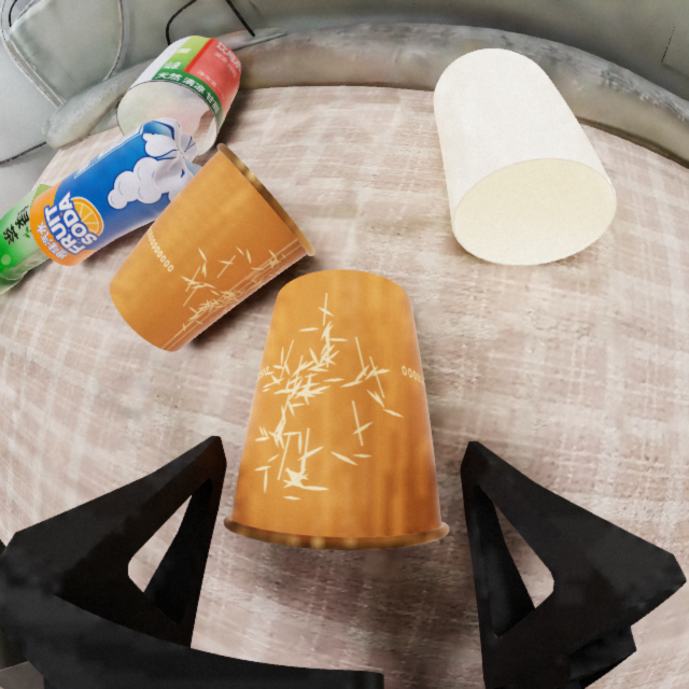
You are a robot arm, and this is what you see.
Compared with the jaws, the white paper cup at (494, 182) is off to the right.
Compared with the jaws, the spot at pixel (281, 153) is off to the left.
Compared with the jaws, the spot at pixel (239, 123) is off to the left.
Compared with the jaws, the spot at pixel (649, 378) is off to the right.
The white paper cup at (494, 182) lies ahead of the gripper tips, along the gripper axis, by 12.0 cm.
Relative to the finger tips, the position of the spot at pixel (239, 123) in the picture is higher.
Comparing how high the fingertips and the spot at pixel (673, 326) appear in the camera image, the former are lower.
